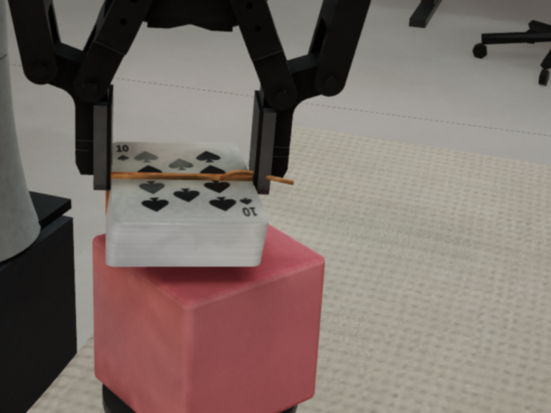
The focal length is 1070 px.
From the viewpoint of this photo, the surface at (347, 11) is 39.4 cm away.
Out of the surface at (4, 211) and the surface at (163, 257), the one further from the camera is the surface at (4, 211).
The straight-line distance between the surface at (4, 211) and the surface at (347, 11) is 44.5 cm.
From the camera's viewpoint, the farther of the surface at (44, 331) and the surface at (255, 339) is the surface at (44, 331).
